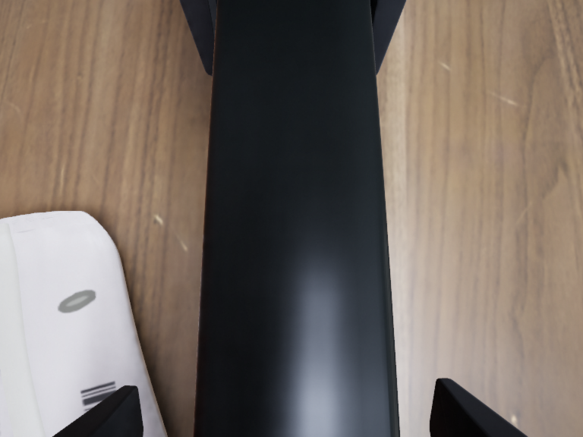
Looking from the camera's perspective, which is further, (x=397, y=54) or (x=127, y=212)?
(x=397, y=54)

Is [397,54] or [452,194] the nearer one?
[452,194]

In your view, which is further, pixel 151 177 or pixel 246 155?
pixel 151 177

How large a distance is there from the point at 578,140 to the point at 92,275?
0.777 ft

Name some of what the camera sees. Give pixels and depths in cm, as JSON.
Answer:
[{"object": "black stapler", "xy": [267, 256], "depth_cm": 7.6}]

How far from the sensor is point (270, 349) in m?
0.071

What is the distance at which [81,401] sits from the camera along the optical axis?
19.8 centimetres

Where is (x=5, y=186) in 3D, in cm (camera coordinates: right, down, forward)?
(-13.7, -1.5, 24.2)

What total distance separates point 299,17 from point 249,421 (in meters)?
0.070

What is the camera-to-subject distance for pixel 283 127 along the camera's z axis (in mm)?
84

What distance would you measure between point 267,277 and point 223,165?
0.80 inches

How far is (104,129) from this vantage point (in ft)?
0.822

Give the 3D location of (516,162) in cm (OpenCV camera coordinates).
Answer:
(10.9, -2.7, 24.6)

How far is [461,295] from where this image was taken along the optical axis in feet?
0.746

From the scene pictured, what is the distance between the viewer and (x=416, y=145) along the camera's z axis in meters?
0.248

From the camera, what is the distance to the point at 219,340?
0.072m

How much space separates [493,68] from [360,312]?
0.750 ft

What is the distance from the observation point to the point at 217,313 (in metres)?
0.073
